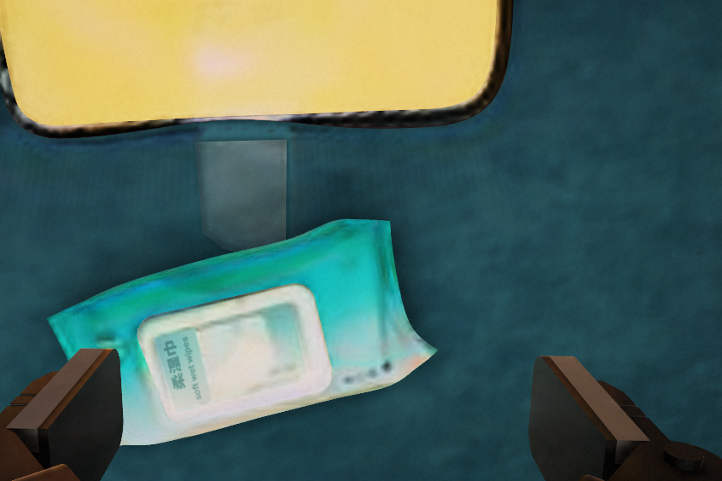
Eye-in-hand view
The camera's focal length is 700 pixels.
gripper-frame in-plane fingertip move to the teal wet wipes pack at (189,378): left 8 cm / down 10 cm
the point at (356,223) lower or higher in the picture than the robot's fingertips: higher
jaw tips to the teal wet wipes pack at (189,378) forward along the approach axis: 23 cm
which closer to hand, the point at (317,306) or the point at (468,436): the point at (317,306)
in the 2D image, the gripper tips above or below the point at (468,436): above
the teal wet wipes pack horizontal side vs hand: left
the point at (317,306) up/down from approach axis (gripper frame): down 6 cm
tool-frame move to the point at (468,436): right 9 cm / down 16 cm / forward 28 cm
